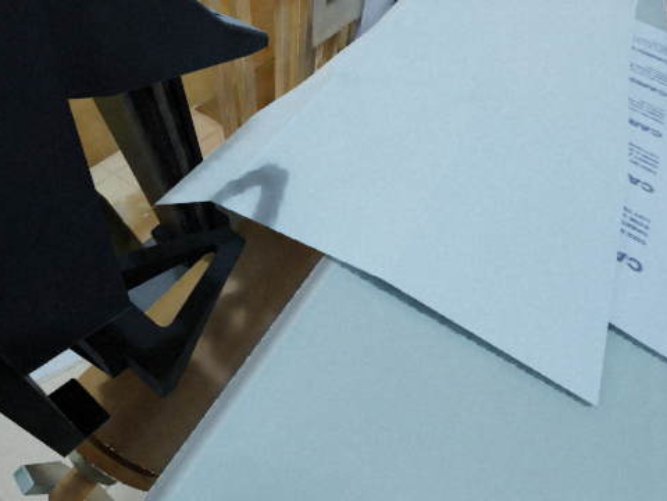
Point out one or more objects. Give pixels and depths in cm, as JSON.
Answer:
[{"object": "white sheet", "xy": [442, 199], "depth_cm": 12.8}]

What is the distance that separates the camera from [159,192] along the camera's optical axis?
1.929 feet

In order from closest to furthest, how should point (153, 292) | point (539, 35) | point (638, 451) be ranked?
point (638, 451), point (539, 35), point (153, 292)

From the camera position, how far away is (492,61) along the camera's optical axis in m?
0.193

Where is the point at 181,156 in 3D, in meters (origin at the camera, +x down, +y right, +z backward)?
(-0.172, -0.280, -0.538)

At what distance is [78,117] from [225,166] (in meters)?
1.300

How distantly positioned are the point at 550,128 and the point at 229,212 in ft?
2.814

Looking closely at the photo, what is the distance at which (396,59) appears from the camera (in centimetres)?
19.3

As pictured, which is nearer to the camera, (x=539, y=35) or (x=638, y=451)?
(x=638, y=451)

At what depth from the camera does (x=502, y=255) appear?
119mm

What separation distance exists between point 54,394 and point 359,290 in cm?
10.3

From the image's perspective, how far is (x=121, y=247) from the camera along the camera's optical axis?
66.2cm

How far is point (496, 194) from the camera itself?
0.133 metres

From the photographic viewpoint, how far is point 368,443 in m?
0.085

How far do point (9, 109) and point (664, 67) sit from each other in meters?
0.370

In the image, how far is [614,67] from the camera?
22.0 cm

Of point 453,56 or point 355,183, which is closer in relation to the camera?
point 355,183

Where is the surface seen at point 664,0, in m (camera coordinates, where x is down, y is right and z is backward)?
(-0.282, 0.374, -0.365)
